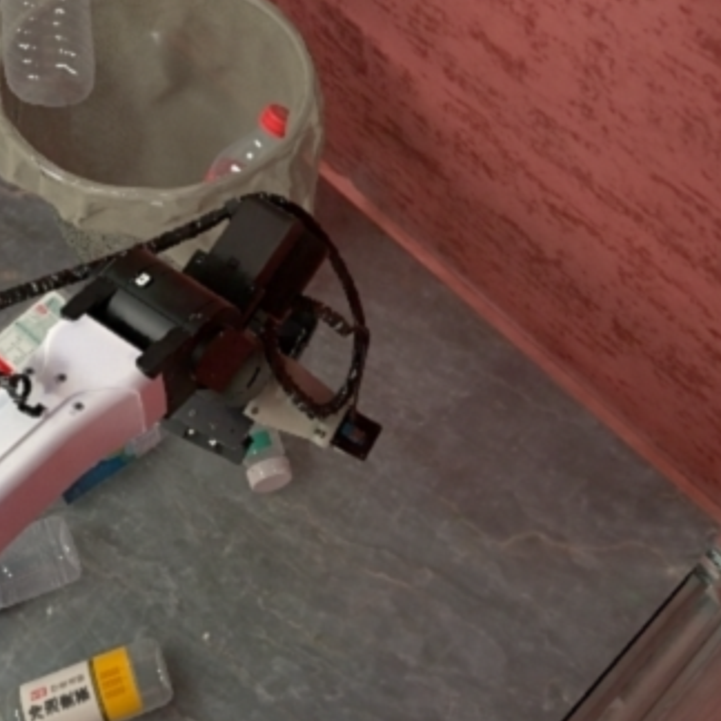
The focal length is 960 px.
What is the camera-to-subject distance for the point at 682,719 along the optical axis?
2.605 feet

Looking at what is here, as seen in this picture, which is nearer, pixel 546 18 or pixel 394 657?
pixel 546 18

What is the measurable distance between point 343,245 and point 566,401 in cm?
30.6

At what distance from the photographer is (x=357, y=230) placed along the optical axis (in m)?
1.106

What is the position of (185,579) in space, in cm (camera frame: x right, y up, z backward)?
(-15.7, -19.9, -89.6)

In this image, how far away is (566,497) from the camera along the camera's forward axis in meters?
0.954

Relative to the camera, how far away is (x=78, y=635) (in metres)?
0.868

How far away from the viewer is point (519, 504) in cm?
94.8

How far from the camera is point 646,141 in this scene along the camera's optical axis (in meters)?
0.746

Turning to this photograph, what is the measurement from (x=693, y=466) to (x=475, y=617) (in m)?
0.279

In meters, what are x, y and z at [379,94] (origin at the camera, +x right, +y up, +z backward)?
(0.021, 0.276, -0.994)

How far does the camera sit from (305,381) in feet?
2.313

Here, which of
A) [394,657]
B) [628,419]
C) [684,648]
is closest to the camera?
[394,657]

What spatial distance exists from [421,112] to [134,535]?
49.2cm

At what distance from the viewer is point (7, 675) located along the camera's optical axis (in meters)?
0.849

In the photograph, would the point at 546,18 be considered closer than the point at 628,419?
Yes

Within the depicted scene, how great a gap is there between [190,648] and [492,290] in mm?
484

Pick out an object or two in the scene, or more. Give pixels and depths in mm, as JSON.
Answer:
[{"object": "clear plastic bottle", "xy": [32, 34], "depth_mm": 678}]
